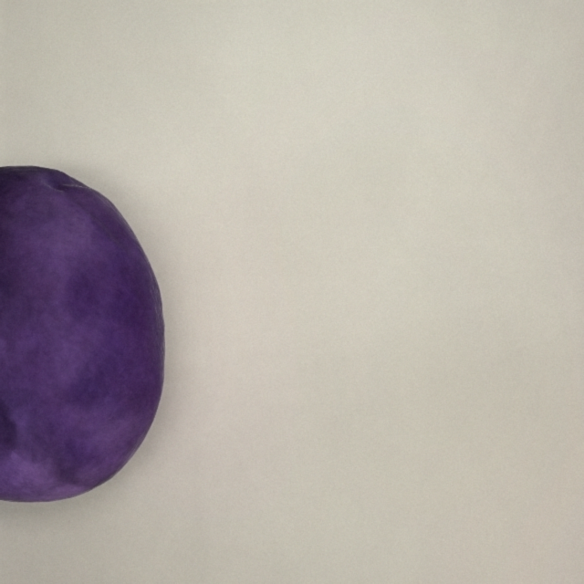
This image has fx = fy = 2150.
**Question:** Camera-to-point at <290, 232> range?
A: 24.2 inches
B: 14.5 inches
**Answer:** A: 24.2 inches

**Question:** Camera-to-point at <352, 38> range?
A: 111.2 inches
B: 52.7 inches
C: 25.0 inches
**Answer:** C: 25.0 inches

**Question:** Camera-to-point at <348, 140> range?
A: 24.6 inches
B: 17.4 inches
**Answer:** A: 24.6 inches

**Question:** Camera-to-point at <252, 334> range?
A: 23.7 inches
B: 50.4 inches
C: 107.0 inches
**Answer:** A: 23.7 inches

**Question:** Camera-to-point at <474, 515> range?
A: 7.6 inches
B: 23.2 inches
C: 13.3 inches
**Answer:** B: 23.2 inches

**Question:** Camera-to-point at <511, 402> range?
A: 16.8 inches
B: 33.4 inches
C: 11.9 inches
D: 23.7 inches
**Answer:** D: 23.7 inches

**Question:** How far from the camera would you say the point at <53, 49> is?
A: 42.5 inches
B: 24.7 inches
**Answer:** B: 24.7 inches

**Question:** What's the as-the-crow-flies distance from the point at <474, 515> to the point at <348, 140>?
A: 9.8 inches
B: 4.6 inches
C: 20.9 inches
**Answer:** B: 4.6 inches

